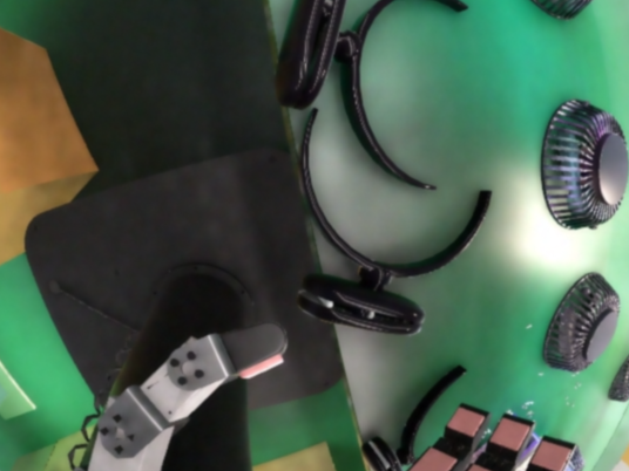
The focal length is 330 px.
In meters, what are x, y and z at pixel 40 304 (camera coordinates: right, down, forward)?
(-1.003, 0.250, 0.886)

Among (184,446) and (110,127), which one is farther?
(110,127)

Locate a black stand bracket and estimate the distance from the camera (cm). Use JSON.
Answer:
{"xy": [356, 305], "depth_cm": 20.2}

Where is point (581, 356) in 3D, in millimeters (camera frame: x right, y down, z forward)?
(333, 156, 295)

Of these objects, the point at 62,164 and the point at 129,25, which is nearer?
the point at 62,164

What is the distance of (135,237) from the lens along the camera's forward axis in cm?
52.4

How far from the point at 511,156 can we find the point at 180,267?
0.519m

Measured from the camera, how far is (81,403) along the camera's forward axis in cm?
100.4

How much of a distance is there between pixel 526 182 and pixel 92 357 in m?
0.804

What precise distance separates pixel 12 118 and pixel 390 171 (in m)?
0.810

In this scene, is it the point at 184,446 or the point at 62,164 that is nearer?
the point at 184,446

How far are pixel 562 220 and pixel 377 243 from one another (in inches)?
8.49

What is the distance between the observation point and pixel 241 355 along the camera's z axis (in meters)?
0.132

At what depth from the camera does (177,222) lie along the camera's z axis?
53.3cm

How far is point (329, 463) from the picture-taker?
3.714 feet

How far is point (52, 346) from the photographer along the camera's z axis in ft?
3.045

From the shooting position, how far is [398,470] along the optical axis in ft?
0.860

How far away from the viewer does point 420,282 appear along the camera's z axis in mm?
262
